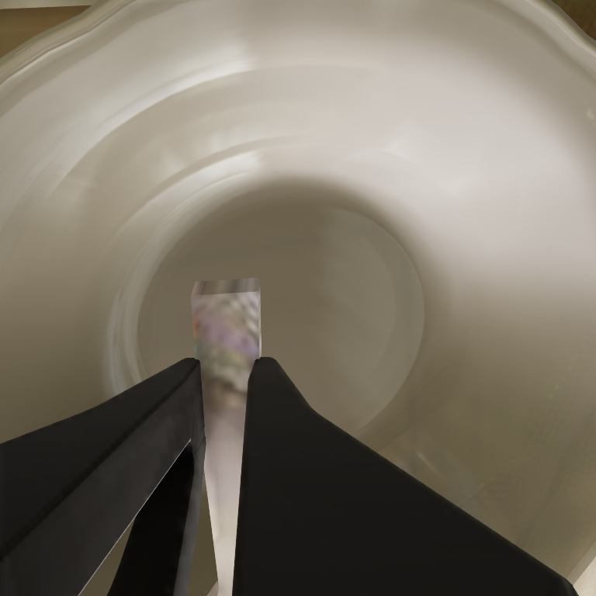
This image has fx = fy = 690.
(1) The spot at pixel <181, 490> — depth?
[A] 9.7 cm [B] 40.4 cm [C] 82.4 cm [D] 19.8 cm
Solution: [A] 9.7 cm
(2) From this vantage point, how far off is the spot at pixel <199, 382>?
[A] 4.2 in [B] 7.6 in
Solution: [A] 4.2 in
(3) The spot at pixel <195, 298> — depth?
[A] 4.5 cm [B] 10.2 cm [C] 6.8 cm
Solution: [B] 10.2 cm
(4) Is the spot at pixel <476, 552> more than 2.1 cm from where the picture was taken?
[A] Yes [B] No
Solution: [A] Yes
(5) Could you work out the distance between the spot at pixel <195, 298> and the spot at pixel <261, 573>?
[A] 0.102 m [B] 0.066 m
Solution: [B] 0.066 m
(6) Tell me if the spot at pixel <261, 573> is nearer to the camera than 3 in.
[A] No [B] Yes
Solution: [B] Yes
